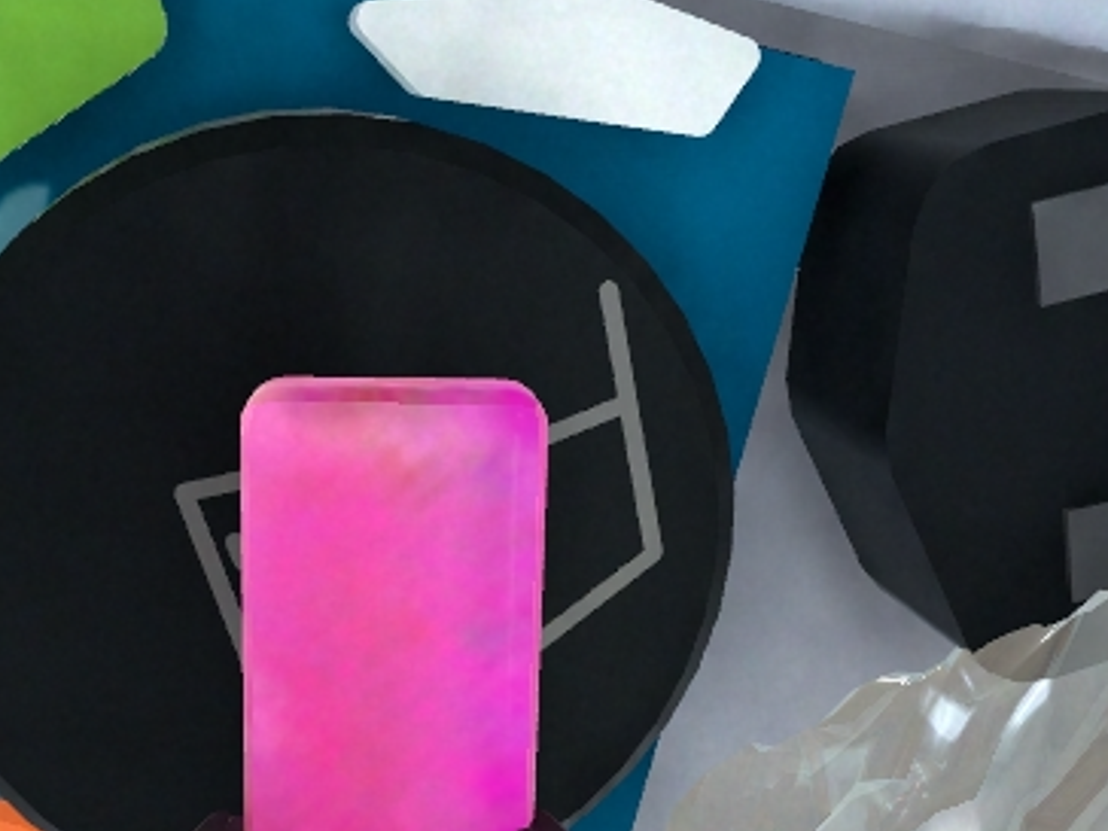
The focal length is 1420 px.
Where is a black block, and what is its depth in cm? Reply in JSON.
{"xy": [1033, 318], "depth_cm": 16.0}
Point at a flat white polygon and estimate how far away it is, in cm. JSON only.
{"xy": [589, 53], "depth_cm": 15.5}
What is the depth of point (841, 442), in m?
0.18
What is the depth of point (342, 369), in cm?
15.1
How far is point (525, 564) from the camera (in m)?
0.11
